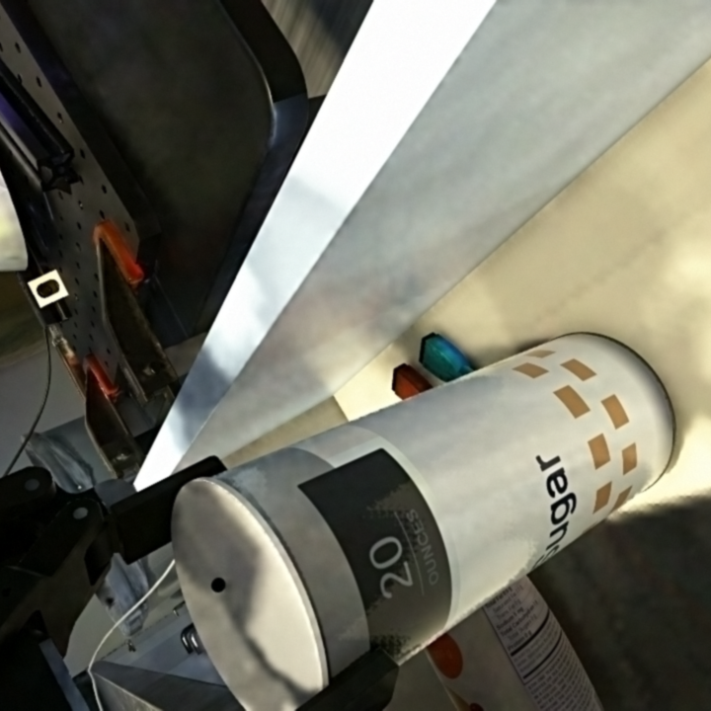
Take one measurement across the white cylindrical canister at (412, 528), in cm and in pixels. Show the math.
Physical span ≈ 19.0 cm
Opposite edges: (190, 615), (676, 425)
Span in the image = √((676 − 190)² + (615 − 425)²) = 522 px
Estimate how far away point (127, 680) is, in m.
0.93
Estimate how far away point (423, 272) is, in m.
0.27
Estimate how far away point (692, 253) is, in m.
0.26
